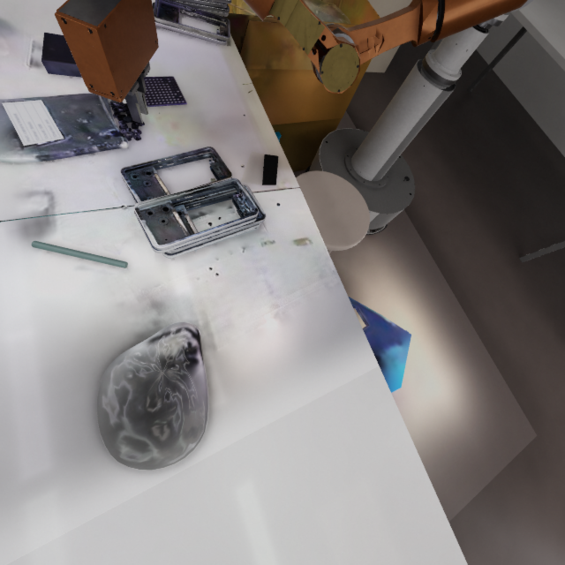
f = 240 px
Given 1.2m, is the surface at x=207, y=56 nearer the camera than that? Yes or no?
yes
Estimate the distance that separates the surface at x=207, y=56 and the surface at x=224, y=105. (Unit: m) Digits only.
0.157
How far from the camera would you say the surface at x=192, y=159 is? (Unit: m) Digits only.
0.453
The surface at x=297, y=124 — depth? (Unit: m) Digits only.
1.193
